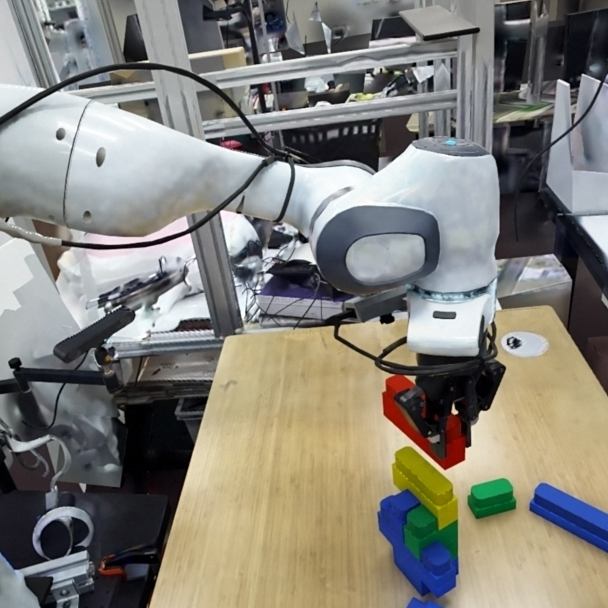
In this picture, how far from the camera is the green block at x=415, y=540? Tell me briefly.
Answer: About 28.9 inches from the camera.
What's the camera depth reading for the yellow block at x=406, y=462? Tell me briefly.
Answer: It's roughly 30.1 inches from the lens.
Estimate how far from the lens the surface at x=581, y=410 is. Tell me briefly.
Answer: I'd estimate 41.1 inches.
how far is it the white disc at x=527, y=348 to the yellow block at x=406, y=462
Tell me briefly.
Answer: Around 22.3 inches, point to point.
